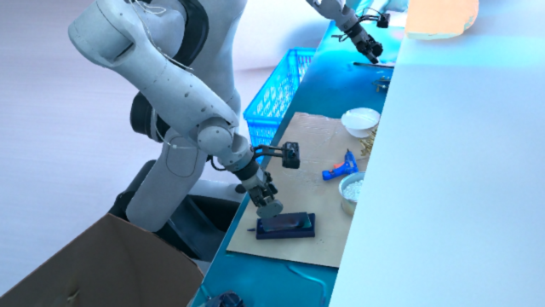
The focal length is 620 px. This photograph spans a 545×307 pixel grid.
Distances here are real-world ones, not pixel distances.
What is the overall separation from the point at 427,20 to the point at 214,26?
528 millimetres

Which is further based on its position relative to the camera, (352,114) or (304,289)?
(352,114)

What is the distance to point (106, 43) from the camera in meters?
1.130

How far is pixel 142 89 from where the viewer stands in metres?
1.204

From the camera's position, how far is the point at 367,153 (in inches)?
68.56

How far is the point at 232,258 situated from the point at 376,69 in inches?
39.52

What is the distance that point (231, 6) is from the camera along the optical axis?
155.7 centimetres

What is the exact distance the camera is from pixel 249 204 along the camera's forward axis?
167.5 cm

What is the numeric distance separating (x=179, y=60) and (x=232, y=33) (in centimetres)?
16.5

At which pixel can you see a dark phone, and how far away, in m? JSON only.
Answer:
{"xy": [298, 220], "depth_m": 1.560}

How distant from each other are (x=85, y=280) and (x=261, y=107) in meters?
1.352

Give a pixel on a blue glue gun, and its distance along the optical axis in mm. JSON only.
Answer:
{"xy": [334, 173], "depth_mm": 1718}

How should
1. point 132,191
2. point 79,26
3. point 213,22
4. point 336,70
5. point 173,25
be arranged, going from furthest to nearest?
1. point 336,70
2. point 132,191
3. point 213,22
4. point 173,25
5. point 79,26

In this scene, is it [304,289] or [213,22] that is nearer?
[304,289]

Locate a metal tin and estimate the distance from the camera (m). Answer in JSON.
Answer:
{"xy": [349, 209], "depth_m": 1.585}

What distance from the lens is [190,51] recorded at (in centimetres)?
160.1

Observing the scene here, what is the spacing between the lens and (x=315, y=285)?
1.435 metres

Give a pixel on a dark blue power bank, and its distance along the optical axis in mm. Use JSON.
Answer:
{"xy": [287, 234], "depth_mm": 1547}

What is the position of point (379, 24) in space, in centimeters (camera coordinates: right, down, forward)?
(35.7, -43.1, 206.3)

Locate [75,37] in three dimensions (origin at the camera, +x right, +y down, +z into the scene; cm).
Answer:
(-35.9, -21.2, 112.7)

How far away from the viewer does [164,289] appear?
1833 mm
